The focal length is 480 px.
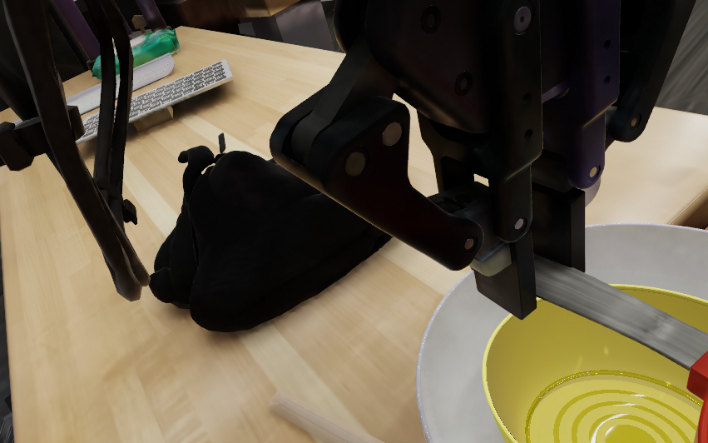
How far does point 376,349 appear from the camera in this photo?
1.072 ft

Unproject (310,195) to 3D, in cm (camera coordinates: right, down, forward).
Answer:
(-3.5, -2.1, 38.1)

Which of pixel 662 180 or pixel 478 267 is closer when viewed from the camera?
pixel 478 267

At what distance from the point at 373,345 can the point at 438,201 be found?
0.693 ft

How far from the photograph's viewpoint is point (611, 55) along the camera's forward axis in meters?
0.123

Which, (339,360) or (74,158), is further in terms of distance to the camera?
(339,360)

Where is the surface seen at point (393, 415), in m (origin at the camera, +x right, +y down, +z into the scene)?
(0.023, 0.116, 0.285)

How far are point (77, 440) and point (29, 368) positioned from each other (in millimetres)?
120

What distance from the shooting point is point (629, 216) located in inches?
14.23

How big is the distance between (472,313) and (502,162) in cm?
14.7

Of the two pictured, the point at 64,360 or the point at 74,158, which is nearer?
the point at 74,158

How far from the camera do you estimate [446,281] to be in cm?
35.8

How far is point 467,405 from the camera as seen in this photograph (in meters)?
0.227

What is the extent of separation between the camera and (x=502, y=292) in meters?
0.167

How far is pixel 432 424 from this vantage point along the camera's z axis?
0.654 ft

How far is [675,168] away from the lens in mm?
387

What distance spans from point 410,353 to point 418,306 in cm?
4.0

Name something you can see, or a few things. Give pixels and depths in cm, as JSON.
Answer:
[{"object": "checkered calibration plate", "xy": [156, 104], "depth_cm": 81.0}, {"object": "black cloth", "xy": [215, 265], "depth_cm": 35.2}, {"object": "white tray", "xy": [151, 73], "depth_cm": 106.4}]
